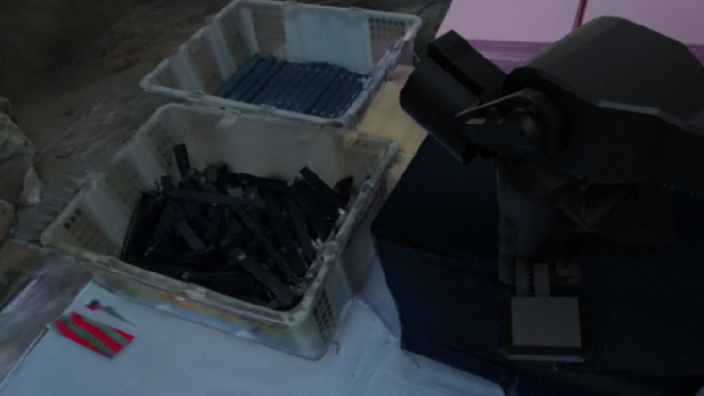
[request] Depth reading at the dark blue slat @ 323,71? Use a full sentence.
[reply] In this image, the depth of the dark blue slat @ 323,71 is roughly 1.360 metres.
[request] farther from camera: the spot at pixel 185,160 than the white crate @ 217,51? (Y/N)
[reply] N.
[request] Can you measure the white crate @ 217,51 to the dark blue slat @ 323,71? Use a full sentence.
[reply] Between the white crate @ 217,51 and the dark blue slat @ 323,71, the distance is 0.242 metres.
[request] Along the viewing direction, how far away is the spot at pixel 203,182? Use a full sentence.
[reply] As far as I can tell, the spot at pixel 203,182 is 1.049 metres from the camera.
[request] How far do you reckon the spot at pixel 414,196 is from the spot at pixel 185,160? Use a full sentence.
[reply] Taking depth into account, the spot at pixel 414,196 and the spot at pixel 185,160 are 0.550 metres apart.
[request] Is the spot at pixel 414,196 at less than 1 metre from the camera? (Y/N)
[reply] Y.
[request] What distance is the spot at pixel 255,133 from the camera at? Use a full sentence.
[reply] Along the camera's viewing axis, the spot at pixel 255,133 is 1.073 metres out.
